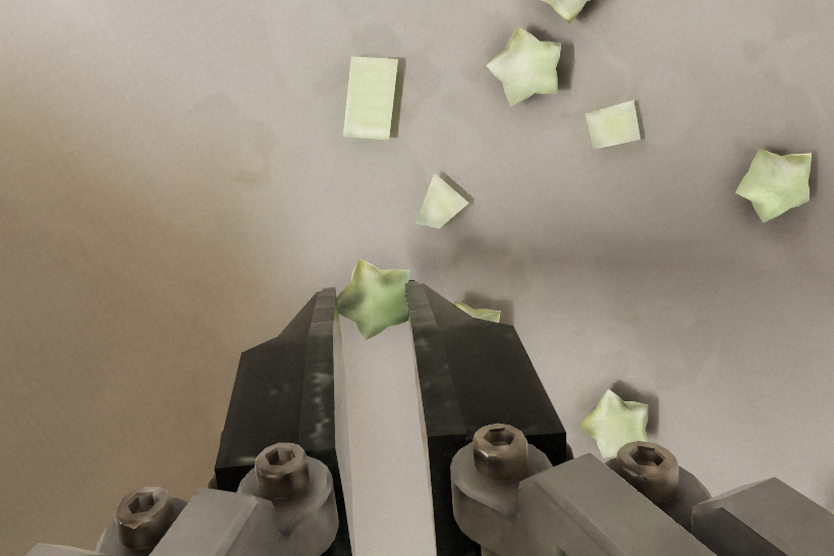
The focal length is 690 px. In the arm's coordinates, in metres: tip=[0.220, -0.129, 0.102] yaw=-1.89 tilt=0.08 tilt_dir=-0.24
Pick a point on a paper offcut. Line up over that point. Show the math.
Paper offcut: pixel (612, 127)
Spot straight below the gripper: (366, 265)
Gap right in the image: about 0.055 m
Gap up in the image: about 0.027 m
Image right, in the arm's axes = (cos(yaw), sin(yaw)) = (cos(-1.89), sin(-1.89)) = (-0.314, -0.949)
Image up, in the arm's axes = (-sin(yaw), cos(yaw)) = (0.949, -0.314)
Move = gap right * image right + gap up * image up = 0.055 * (-0.314, -0.949) + 0.027 * (0.949, -0.314) = (0.008, -0.061) m
New position = tip + move = (0.220, -0.129) + (0.008, -0.061) = (0.228, -0.190) m
Distance to move = sqrt(0.008^2 + (-0.061)^2) = 0.062 m
Lined up already (within 0.02 m)? 0.062 >= 0.02, so no
